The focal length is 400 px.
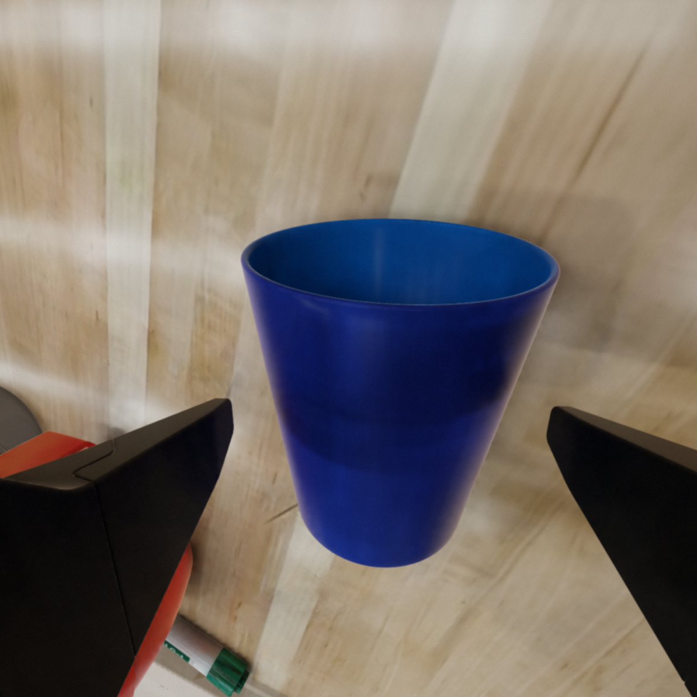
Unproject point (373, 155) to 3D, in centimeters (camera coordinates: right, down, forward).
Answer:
(0.9, -6.8, 14.3)

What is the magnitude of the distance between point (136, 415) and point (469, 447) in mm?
205

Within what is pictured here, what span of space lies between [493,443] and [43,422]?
28.8 centimetres

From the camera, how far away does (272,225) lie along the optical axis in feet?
0.54

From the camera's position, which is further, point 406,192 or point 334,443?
point 406,192

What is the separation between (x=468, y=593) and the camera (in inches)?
7.86

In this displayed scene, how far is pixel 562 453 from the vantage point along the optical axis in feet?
0.33

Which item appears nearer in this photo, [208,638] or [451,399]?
[451,399]

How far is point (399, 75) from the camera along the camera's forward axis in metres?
0.13

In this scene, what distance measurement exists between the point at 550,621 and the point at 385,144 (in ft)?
0.73

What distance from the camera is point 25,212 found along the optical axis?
0.21m

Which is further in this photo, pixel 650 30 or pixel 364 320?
pixel 650 30

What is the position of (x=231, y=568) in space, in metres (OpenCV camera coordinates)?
(-0.077, 0.144, 0.259)

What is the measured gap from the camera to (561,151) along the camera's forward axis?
0.12 metres

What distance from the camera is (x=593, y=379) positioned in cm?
14.5

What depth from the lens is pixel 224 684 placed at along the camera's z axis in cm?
28.0

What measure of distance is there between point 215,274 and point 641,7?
6.52 inches
